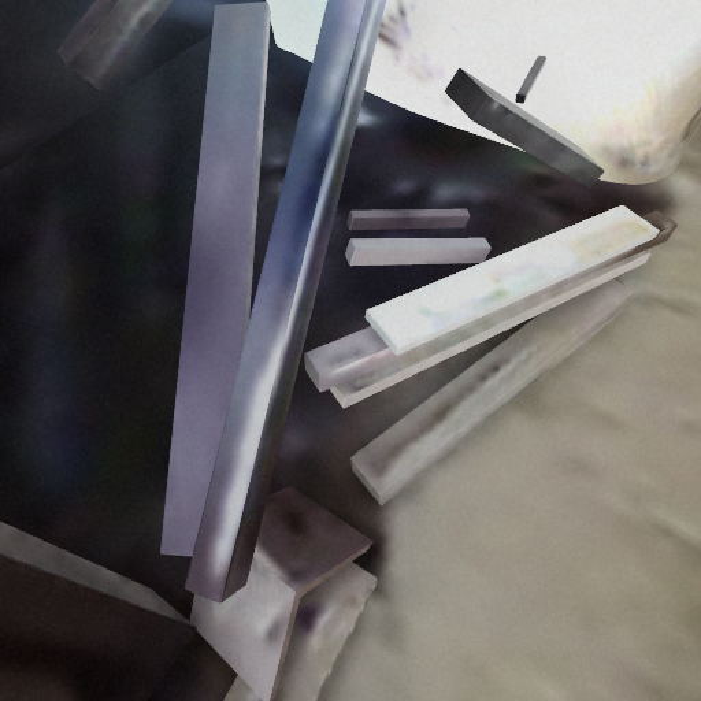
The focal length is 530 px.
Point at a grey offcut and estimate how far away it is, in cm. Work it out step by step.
Position in the image: (529, 359)
Edge pixels: (477, 361), (509, 402)
Apparent span = sqrt((509 - 477)^2 + (402 - 361)^2) = 52 px
Real span: about 2.5 cm
Depth = focal length * real span / apparent span = 530 * 2.5 / 52 = 25.5 cm
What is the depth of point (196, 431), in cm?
18.6
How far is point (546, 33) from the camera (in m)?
0.299
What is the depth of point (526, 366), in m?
0.253
